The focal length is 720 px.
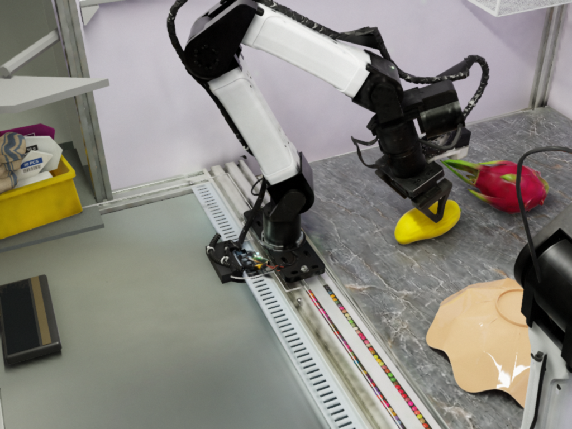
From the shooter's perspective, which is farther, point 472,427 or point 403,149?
point 403,149

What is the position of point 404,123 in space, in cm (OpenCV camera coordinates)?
(17.3, -13.2, 104.9)

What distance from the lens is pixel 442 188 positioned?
112.0 centimetres

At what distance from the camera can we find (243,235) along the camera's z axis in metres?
1.222

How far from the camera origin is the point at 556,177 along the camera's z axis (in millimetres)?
1394

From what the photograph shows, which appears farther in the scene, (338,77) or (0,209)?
(0,209)

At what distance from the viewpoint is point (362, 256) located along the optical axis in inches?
47.46

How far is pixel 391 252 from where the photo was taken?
1.213 metres

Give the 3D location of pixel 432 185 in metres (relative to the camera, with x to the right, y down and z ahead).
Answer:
(0.225, -0.045, 1.113)

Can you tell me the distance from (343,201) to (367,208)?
0.159 feet

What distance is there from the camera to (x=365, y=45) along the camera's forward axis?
1036mm

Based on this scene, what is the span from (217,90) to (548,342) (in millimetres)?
618

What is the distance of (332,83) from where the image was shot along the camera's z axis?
1016 mm

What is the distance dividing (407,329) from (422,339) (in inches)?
1.09

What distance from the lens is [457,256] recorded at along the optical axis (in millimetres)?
1199

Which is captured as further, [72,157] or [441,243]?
[72,157]

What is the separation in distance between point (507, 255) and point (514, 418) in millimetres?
343
